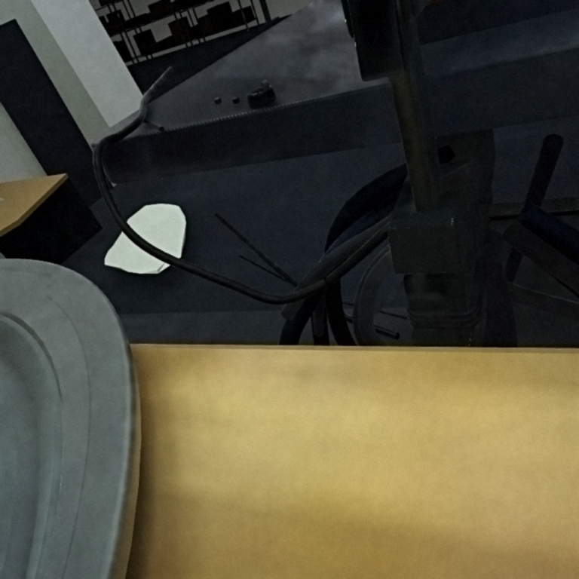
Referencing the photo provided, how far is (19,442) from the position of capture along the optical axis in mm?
120

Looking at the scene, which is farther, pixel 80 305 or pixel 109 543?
pixel 80 305

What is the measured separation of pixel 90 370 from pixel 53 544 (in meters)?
0.043

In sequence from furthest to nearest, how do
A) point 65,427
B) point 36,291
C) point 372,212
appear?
point 372,212, point 36,291, point 65,427

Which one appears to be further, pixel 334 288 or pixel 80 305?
pixel 334 288

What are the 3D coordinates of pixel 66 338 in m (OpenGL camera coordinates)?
(-0.058, -0.013, -0.134)

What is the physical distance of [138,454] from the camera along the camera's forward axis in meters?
0.094

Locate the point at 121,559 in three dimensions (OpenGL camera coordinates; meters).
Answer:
(-0.025, -0.040, -0.076)

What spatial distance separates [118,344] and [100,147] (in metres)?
0.095

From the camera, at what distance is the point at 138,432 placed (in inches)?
3.87

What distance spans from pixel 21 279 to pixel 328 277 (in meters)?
0.107

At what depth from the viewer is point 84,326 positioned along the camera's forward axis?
13.5cm

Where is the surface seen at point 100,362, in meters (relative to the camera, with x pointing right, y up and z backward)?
(-0.044, -0.017, -0.118)

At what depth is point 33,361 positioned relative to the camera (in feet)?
0.451

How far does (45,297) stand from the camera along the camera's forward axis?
160 millimetres

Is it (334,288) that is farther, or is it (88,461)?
(334,288)

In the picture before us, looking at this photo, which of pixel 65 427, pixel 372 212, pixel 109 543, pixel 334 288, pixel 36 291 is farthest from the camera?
pixel 334 288

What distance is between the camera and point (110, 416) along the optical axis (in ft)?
0.331

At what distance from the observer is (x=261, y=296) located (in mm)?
167

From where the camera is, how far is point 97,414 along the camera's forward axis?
103mm

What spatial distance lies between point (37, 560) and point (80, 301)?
0.256 feet

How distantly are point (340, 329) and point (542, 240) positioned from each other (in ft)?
0.311

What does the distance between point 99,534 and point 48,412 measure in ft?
0.156
